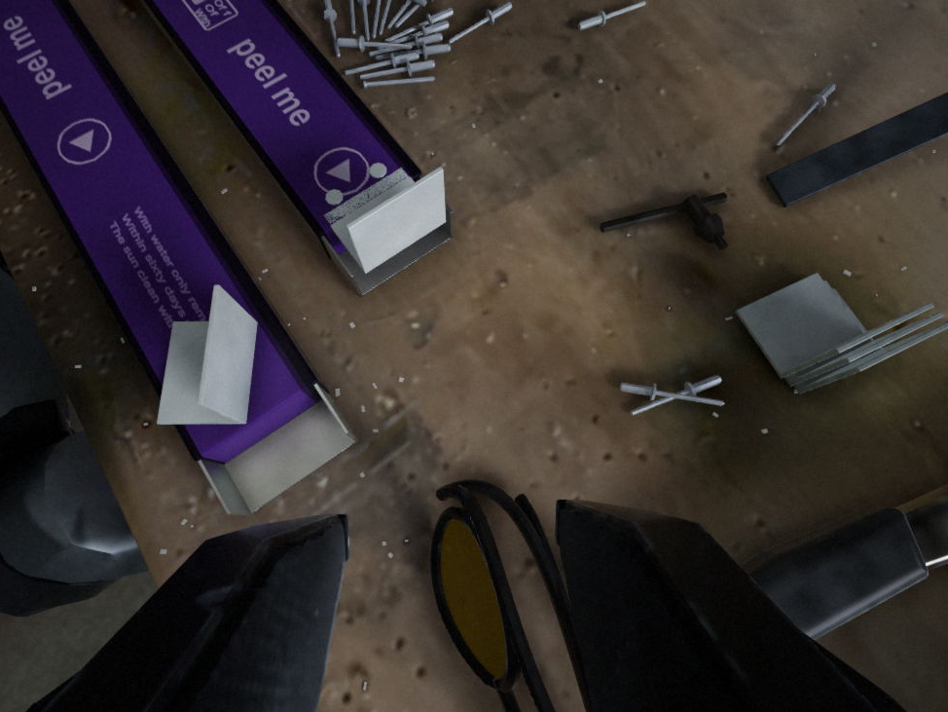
<question>Is the long black bar @ x=783, y=181 on the gripper's right or left side?</question>
<answer>Right</answer>
<question>Is the angle bracket @ x=195, y=365 on the gripper's right or left side?</question>
<answer>Left</answer>
<question>Is the long purple beam @ x=365, y=203 on the gripper's right or left side?</question>
<answer>Left</answer>
<question>Is the black glasses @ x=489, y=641 on the gripper's right or left side?</question>
<answer>Right</answer>
<question>Is the surface at x=847, y=167 on the gripper's right or left side?</question>
<answer>Right</answer>
<question>Is the surface at x=515, y=670 on the gripper's right or left side?</question>
<answer>Right</answer>
<question>If I wanted my jaws lined up with the surface at x=227, y=351, how far would I slide sideways?</question>
<answer>Left: 7.8 cm</answer>
